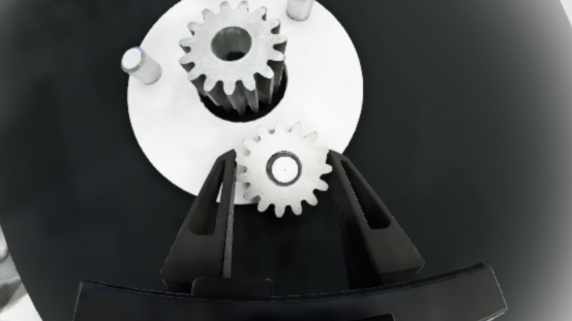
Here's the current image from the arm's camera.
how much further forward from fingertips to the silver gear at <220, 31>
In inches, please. Still 0.2 inches.
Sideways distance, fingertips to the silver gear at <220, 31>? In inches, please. Roughly 1.0 inches left.
